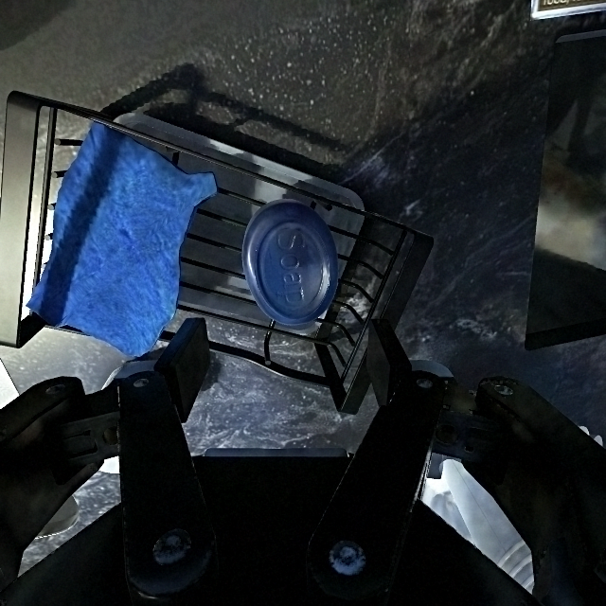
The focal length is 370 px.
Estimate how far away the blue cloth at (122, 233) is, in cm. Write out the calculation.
True size ~ 10.0 cm
Endpoints: (87, 335), (152, 149)
Apparent size = sqrt((152 - 87)**2 + (335 - 149)**2) = 197 px
Depth = focal length * true size / apparent size = 370 * 10.0 / 197 = 18.8 cm
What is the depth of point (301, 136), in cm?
24.0
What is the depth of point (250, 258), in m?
0.201
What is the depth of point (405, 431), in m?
0.072
